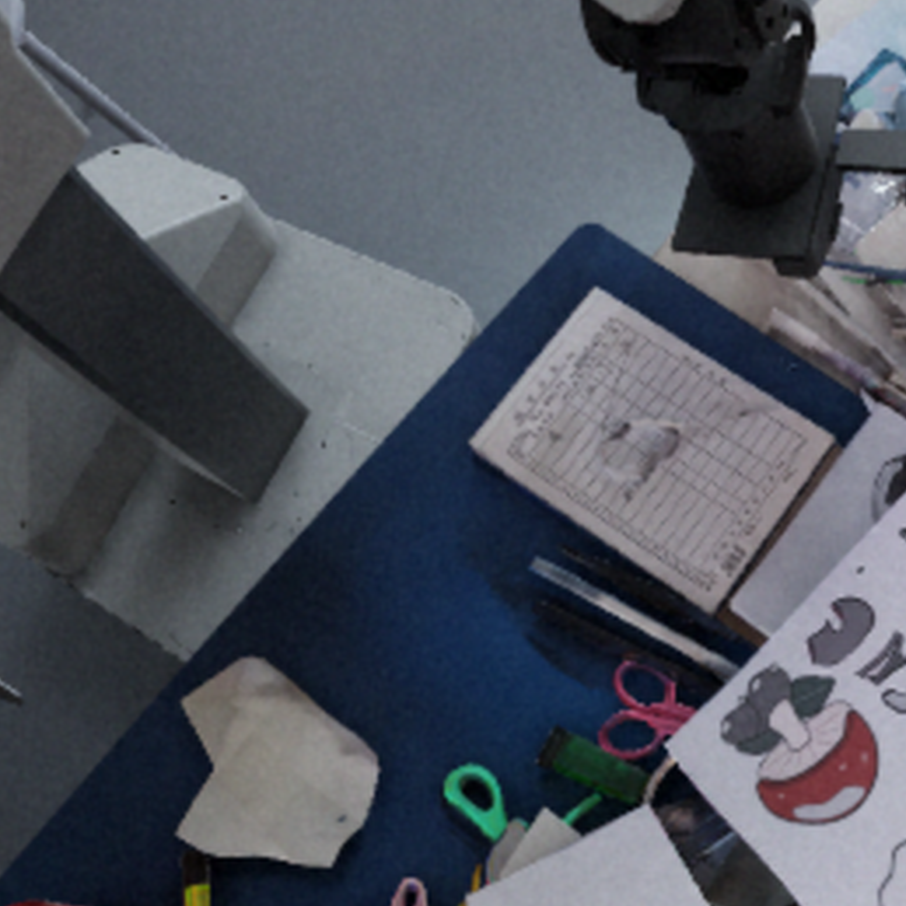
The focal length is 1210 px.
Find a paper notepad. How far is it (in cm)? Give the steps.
Location: (585, 418)
Endpoints: (613, 548), (735, 374)
Apparent size = sqrt((735 - 613)^2 + (548 - 374)^2) = 213 px
Real size ≈ 12.4 cm
Distance from the camera = focal length * real size / apparent size = 1210 * 12.4 / 213 = 70.4 cm
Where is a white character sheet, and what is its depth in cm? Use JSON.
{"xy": [876, 676], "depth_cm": 55.8}
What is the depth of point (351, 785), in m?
0.647
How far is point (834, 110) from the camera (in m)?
0.553
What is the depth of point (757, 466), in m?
0.676
